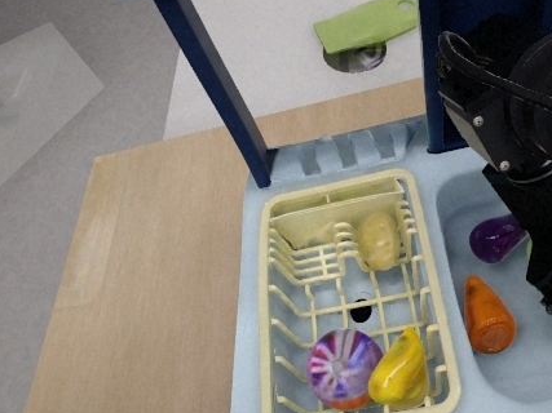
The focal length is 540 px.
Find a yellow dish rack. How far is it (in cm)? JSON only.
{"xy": [305, 218], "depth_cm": 37.6}
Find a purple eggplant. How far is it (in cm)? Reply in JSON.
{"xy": [498, 234], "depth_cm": 36.5}
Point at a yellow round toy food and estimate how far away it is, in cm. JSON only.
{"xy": [371, 234], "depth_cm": 35.7}
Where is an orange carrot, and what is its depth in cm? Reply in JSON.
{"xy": [485, 309], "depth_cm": 33.5}
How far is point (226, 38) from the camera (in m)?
0.74
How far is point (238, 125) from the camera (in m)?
0.34
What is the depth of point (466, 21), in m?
0.33
